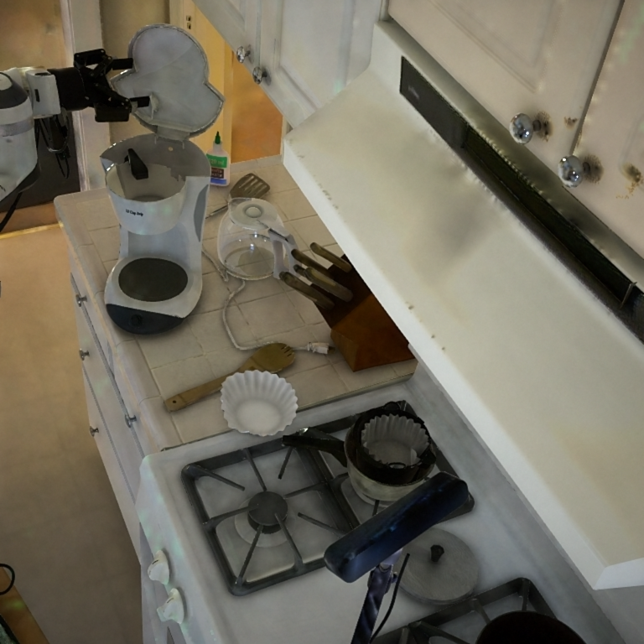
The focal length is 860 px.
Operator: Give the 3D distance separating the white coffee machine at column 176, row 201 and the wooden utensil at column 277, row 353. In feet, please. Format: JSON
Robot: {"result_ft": 1.2}
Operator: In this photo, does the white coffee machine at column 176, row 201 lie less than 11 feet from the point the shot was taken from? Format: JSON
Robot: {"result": true}
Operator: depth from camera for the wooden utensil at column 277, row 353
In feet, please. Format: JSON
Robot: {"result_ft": 5.6}
